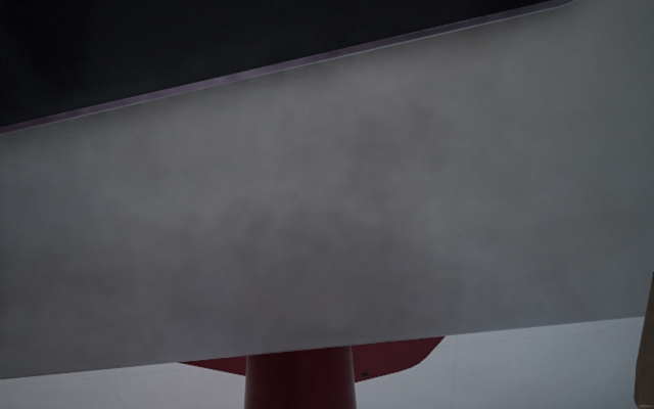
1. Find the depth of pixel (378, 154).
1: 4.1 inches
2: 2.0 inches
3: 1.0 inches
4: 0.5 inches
1
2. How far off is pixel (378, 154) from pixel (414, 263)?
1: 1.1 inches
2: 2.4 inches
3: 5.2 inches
1
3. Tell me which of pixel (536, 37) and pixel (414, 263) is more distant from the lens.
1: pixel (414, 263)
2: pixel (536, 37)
1
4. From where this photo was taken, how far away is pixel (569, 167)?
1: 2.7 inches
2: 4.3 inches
2
